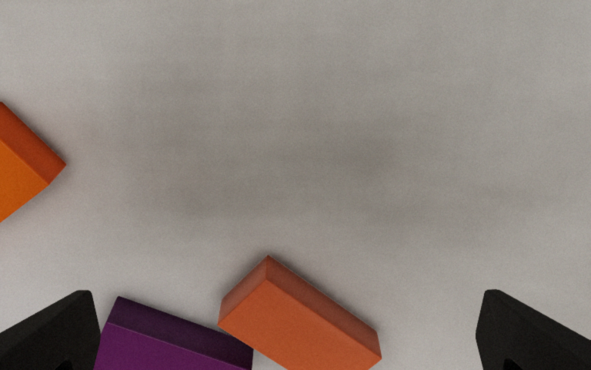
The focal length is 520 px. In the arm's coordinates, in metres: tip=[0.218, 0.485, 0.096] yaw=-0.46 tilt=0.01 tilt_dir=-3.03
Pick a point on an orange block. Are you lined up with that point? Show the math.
Orange block: at (284, 328)
Where the gripper would land: (290, 173)
Offset right in the image: about -0.002 m
Offset up in the image: about -0.055 m
Image right, in the arm's axes = (cos(yaw), sin(yaw)) = (cos(-0.46), sin(-0.46)) = (0.896, -0.444)
Image up, in the arm's axes = (-sin(yaw), cos(yaw)) = (0.444, 0.896)
Move = offset right * image right + offset up * image up = -0.002 * (0.896, -0.444) + (-0.055) * (0.444, 0.896) = (-0.026, -0.048) m
Goal = tip + move = (0.218, 0.485) + (-0.026, -0.048) = (0.192, 0.437) m
Distance to move = sqrt((-0.026)^2 + (-0.048)^2) = 0.055 m
Lined up (within 0.02 m)? 0.055 >= 0.02, so no
